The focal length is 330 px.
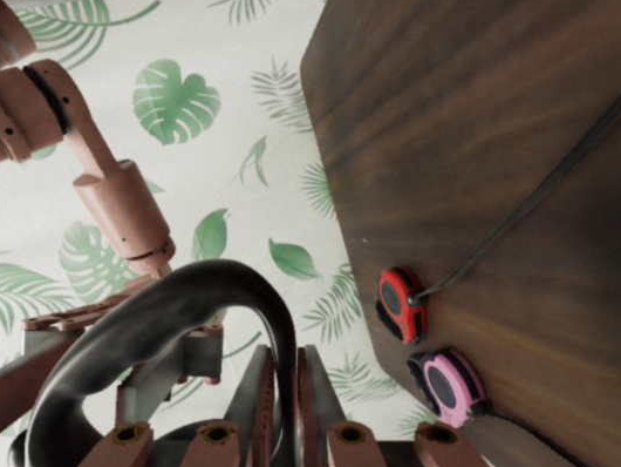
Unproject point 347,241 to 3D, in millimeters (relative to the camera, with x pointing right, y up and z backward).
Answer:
(68, -16, -635)

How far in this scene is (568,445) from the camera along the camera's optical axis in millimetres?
278

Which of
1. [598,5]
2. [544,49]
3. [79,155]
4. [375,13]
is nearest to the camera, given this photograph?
[598,5]

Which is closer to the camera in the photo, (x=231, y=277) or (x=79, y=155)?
(x=231, y=277)

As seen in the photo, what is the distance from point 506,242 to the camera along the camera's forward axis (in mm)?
282

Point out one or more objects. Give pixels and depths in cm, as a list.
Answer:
- red retractable leash housing [405,302]: 41.7 cm
- pink retractable leash housing [438,377]: 38.8 cm

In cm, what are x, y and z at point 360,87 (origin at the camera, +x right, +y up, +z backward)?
(6.1, 18.3, -43.3)

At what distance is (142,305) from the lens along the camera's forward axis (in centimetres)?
10.1

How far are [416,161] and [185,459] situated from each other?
0.356m

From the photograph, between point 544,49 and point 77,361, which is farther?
point 544,49

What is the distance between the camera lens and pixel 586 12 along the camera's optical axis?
0.628ft

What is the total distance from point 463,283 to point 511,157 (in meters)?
0.140

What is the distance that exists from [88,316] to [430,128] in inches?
12.60

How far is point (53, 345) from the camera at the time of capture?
14.6cm

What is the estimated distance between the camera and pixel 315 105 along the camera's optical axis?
1.945 ft

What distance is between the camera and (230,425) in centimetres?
6.8

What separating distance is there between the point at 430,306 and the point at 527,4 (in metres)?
0.307

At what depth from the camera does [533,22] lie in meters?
0.218
